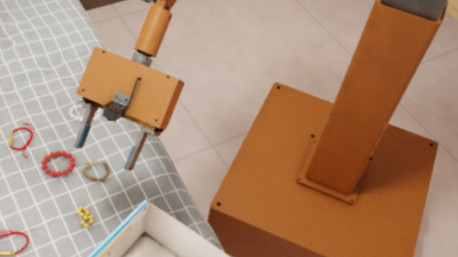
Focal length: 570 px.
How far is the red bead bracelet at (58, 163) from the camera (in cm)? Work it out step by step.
Physical size ~ 7.7 cm
Edges: (41, 163), (75, 163)
Size in the image = 75 - 41 = 34 px
Distance from the camera = focal length * physical size / size in the image = 570 * 7.7 / 34 = 129.1 cm
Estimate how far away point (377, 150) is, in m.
1.76
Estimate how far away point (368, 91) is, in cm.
133.4
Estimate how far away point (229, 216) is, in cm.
157.2
